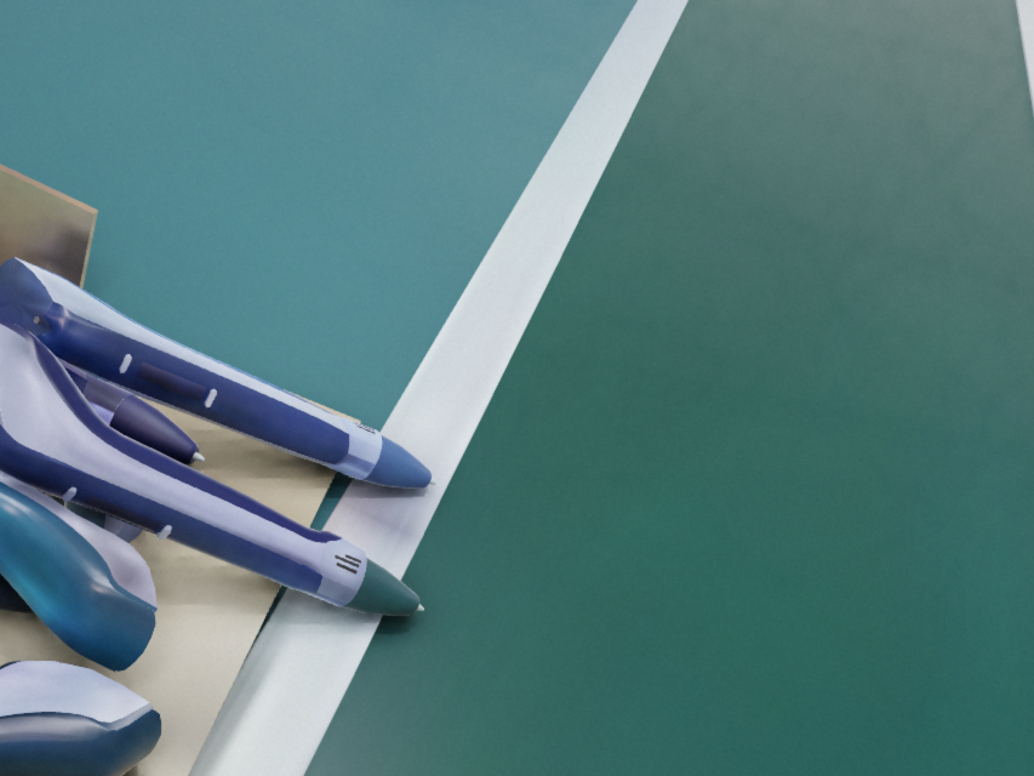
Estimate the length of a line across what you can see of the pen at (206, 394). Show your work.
Physical span ≈ 2.4 cm
Edges: (196, 417), (222, 362)
Span in pixels = √((222 − 196)² + (417 − 362)²) = 61 px
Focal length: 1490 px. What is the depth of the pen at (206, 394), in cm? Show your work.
Depth = focal length × physical span ÷ span in pixels = 1490 × 2.4 ÷ 61 = 58.6 cm
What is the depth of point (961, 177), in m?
1.091
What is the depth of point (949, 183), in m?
1.073
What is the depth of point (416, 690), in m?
0.521
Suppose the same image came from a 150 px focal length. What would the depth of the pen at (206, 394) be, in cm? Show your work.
Depth = focal length × physical span ÷ span in pixels = 150 × 2.4 ÷ 61 = 5.9 cm
